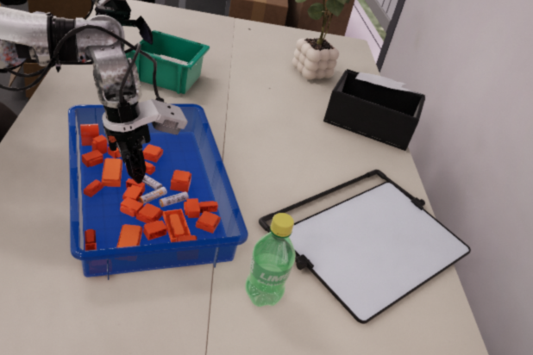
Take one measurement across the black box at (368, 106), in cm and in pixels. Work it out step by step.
True size: about 19.5 cm
Opposite edges: (331, 94), (418, 123)
Size in pixels = sqrt((418 - 331)^2 + (123 - 94)^2) = 92 px
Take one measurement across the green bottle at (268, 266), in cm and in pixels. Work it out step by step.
True size: about 5.5 cm
Opposite edges: (251, 261), (289, 274)
Size in pixels = sqrt((289 - 251)^2 + (274 - 261)^2) = 40 px
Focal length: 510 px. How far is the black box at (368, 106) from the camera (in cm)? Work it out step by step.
Distance from the camera = focal length * true size / size in pixels = 510 * 19.5 / 92 = 108.1 cm
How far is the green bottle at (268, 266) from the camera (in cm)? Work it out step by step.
Distance from the camera = focal length * true size / size in pixels = 510 * 5.5 / 40 = 70.1 cm
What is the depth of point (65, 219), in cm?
79.8
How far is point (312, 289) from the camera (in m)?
0.774
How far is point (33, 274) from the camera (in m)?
0.710
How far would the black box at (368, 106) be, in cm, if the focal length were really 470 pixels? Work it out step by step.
Distance from the camera = focal length * true size / size in pixels = 470 * 19.5 / 92 = 99.6 cm
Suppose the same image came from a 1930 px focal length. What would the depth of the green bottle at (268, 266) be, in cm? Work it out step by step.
Distance from the camera = focal length * true size / size in pixels = 1930 * 5.5 / 40 = 265.4 cm
